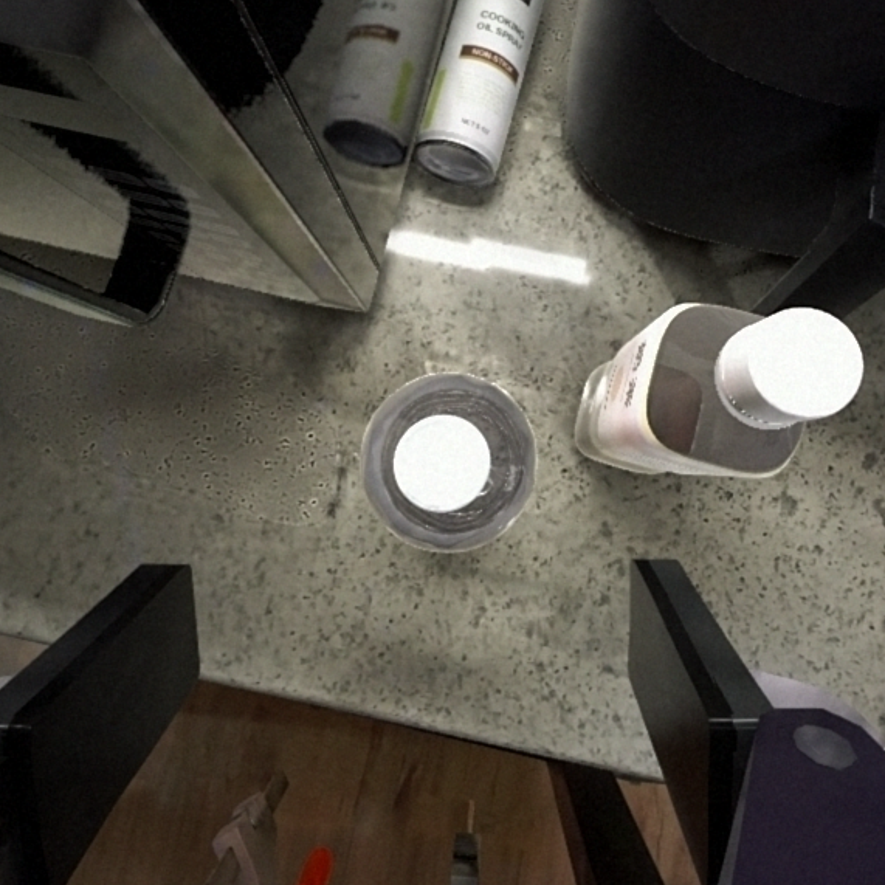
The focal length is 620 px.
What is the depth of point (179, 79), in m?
0.145
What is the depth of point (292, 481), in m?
0.374
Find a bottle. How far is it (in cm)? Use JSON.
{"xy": [681, 419], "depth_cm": 20.8}
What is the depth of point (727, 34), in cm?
23.3
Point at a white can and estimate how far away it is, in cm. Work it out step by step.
Position in the image: (506, 11)
Edge pixels: (454, 10), (534, 32)
Span in the image = √((534 − 454)² + (32 − 10)²) = 83 px
Physical span ≈ 5.1 cm
Distance = focal length × physical span / span in the image = 620 × 5.1 / 83 = 38.1 cm
